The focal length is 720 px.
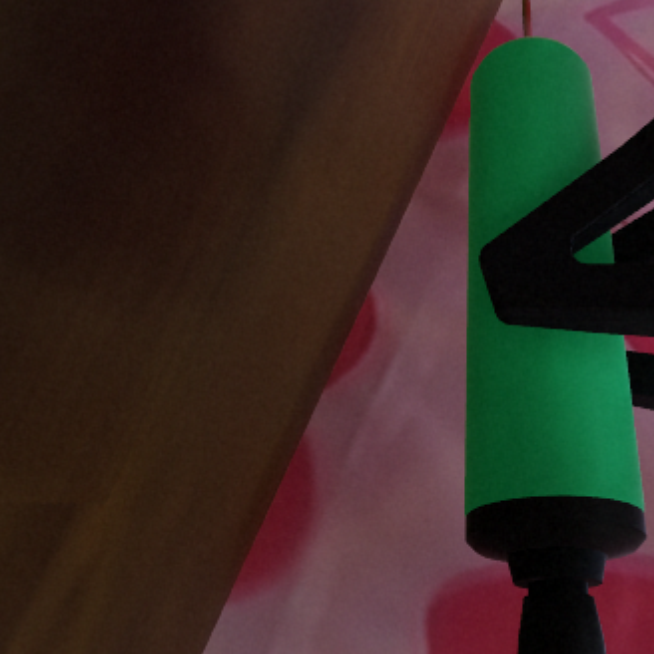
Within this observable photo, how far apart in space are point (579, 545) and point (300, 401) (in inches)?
10.61

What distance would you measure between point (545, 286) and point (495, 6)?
426mm

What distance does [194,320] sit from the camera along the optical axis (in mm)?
259

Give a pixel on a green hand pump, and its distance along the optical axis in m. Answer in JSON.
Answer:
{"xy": [563, 523], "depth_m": 0.102}

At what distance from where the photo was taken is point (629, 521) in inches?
4.08

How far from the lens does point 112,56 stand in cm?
18.6

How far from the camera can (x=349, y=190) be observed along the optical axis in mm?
344

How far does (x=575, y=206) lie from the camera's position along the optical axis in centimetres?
11.9

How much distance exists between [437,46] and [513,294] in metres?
0.317

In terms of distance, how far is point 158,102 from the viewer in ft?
0.676

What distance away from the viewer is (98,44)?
181 mm

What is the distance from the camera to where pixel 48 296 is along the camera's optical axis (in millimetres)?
195

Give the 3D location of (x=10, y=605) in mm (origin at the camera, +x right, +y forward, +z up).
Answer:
(-82, 223, -74)

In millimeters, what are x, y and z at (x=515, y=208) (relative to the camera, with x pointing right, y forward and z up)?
(36, 129, 22)
